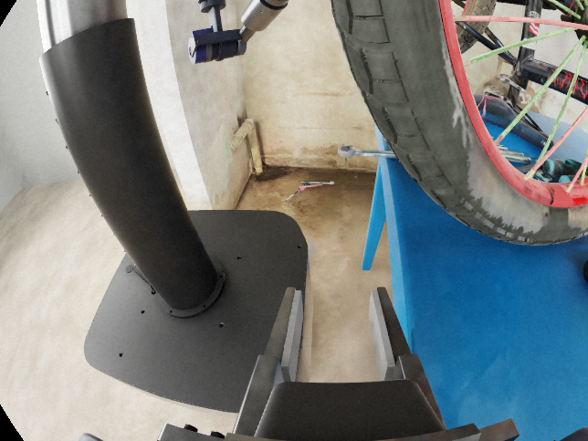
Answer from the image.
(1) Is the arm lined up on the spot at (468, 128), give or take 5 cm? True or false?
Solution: False.
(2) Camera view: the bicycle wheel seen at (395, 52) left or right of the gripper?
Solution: Relative to my fingers, the bicycle wheel seen at (395, 52) is on my right.
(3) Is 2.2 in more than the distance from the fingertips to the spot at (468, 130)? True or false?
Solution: False.
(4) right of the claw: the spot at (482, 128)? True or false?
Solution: True.
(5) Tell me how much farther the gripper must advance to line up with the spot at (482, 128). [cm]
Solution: The approach-axis offset between the TCP and the spot at (482, 128) is 4.1 cm.
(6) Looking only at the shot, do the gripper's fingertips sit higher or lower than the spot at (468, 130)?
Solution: In the shot, the gripper's fingertips appear lower than the spot at (468, 130).
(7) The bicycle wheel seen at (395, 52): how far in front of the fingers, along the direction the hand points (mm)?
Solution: Counting only the direction the gripper points, the bicycle wheel seen at (395, 52) is ahead of the jaw tips by 15 mm.
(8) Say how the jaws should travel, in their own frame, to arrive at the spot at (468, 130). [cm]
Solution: In the end effector's own frame, reaching the spot at (468, 130) takes a move of 7.7 cm right, 8.7 cm up and 3.6 cm forward.
